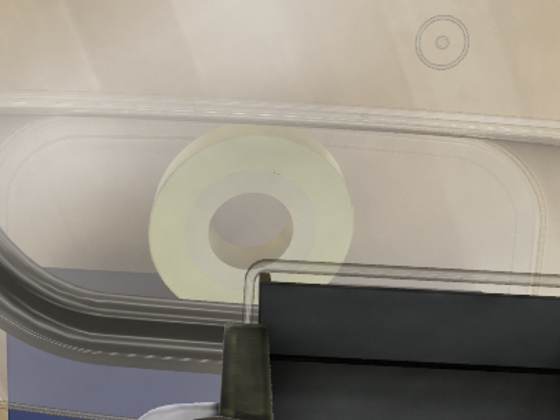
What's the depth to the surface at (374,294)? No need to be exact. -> approximately 16cm
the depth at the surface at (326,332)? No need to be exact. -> approximately 16cm
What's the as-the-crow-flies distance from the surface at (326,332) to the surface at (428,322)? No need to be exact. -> approximately 2cm
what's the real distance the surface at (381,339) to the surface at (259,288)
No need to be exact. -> approximately 2cm
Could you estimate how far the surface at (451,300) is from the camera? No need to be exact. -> approximately 16cm
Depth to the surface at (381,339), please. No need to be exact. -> approximately 16cm
